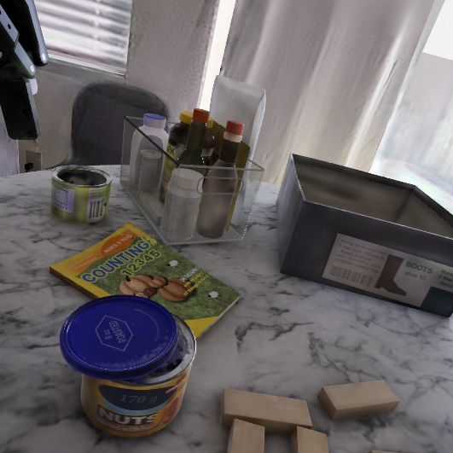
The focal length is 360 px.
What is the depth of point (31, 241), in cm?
46.7
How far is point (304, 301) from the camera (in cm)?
48.8
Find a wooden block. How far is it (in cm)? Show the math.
Pixel: (278, 419)
Endpoints: (220, 406), (310, 419)
Size in pixels = √((310 - 220)² + (419 - 406)²) = 91 px
True size ≈ 7.7 cm
Distance from the camera = focal length × true size / size in pixels = 360 × 7.7 / 91 = 30.5 cm
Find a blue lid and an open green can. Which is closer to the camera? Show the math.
Blue lid: pixel (113, 346), depth ≈ 26.1 cm
Open green can: pixel (74, 199), depth ≈ 51.1 cm
Compare the depths: 26.1 < 51.1
Closer to the camera: blue lid
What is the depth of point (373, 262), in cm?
51.1
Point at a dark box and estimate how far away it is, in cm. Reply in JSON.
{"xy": [375, 229], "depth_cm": 49.0}
